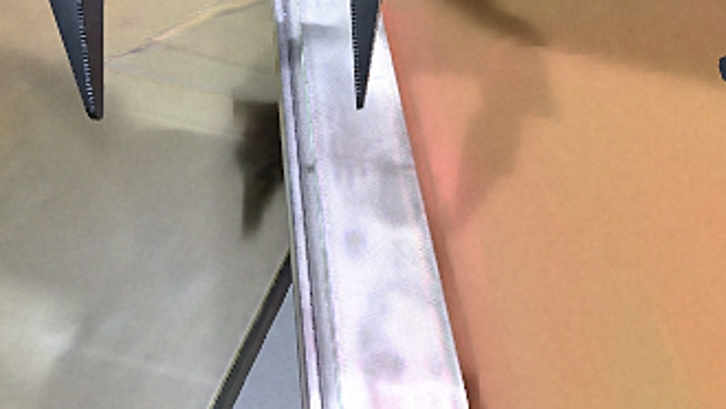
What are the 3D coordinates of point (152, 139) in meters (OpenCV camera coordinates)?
(-0.074, -0.023, 0.348)

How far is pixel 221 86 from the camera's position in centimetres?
37.2

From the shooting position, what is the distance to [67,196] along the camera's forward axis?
0.33 metres

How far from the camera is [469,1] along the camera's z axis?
425 mm

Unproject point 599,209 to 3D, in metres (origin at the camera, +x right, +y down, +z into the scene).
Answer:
(0.083, 0.002, 0.331)

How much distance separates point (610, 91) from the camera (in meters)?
0.38

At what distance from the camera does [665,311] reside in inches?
11.76

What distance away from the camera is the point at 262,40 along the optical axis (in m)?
0.40

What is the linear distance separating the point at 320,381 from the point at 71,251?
0.340 feet

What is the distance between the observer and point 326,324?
0.859ft

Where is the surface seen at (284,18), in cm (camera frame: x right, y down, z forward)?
(-2.9, -6.9, 36.4)

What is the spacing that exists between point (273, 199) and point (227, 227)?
0.02 meters

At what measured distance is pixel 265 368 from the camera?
3.542 ft

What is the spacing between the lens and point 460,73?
15.14 inches
